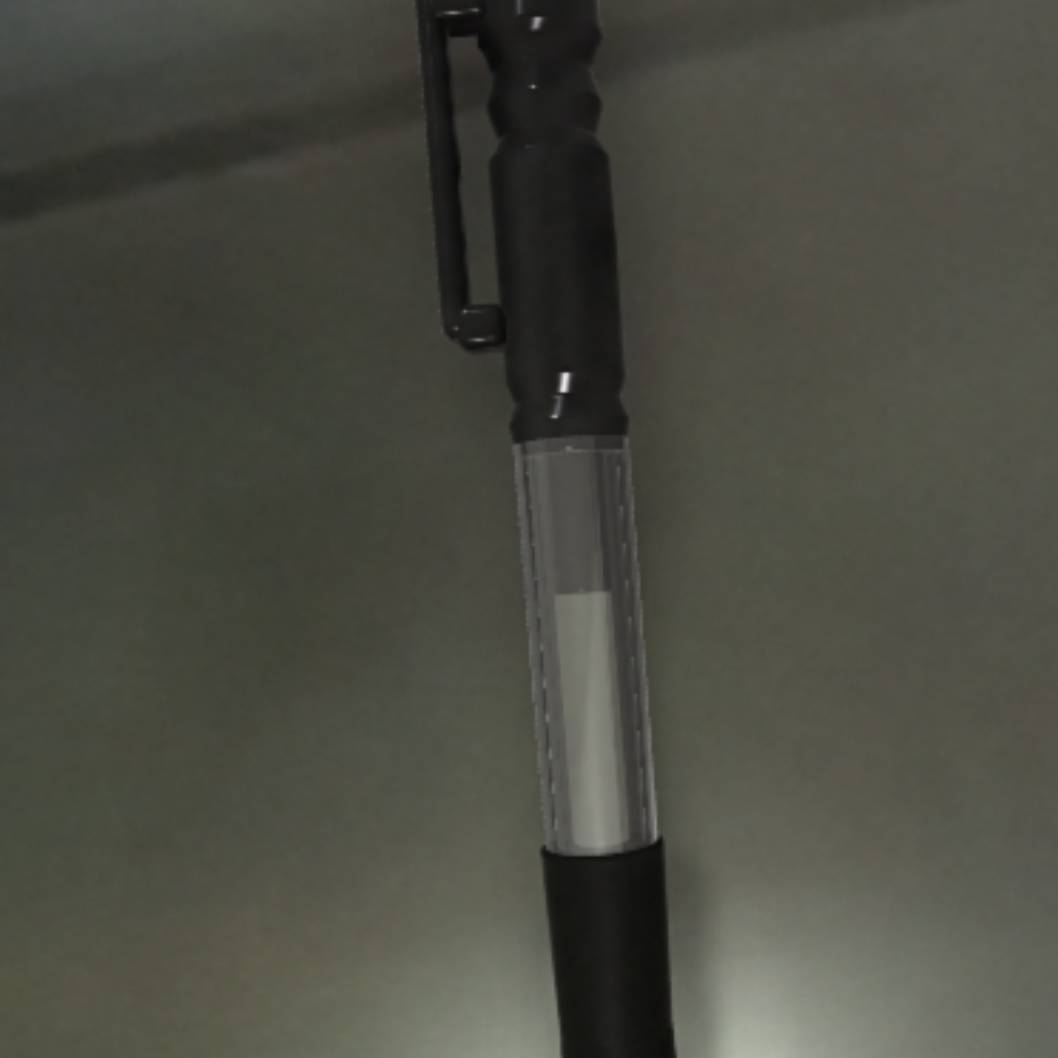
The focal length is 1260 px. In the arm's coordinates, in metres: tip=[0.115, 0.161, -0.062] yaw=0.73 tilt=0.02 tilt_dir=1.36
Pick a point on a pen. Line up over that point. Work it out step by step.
Pen: pixel (564, 393)
Spot straight below the gripper: (615, 921)
Offset right in the image ≈ -0.005 m
Offset up in the image ≈ 0.049 m
Image right, in the arm's axes = (cos(yaw), sin(yaw)) = (cos(0.73), sin(0.73)) = (0.745, 0.667)
Image up, in the arm's axes = (-sin(yaw), cos(yaw)) = (-0.667, 0.745)
Move = offset right × image right + offset up × image up = -0.005 × (0.745, 0.667) + 0.049 × (-0.667, 0.745) = (-0.036, 0.033) m
Goal = tip + move = (0.115, 0.161) + (-0.036, 0.033) = (0.079, 0.194) m
Length of the move = √((-0.036)² + 0.033²) = 0.049 m
Already lined up (within 0.02 m)? 0.049 ≥ 0.02, so no
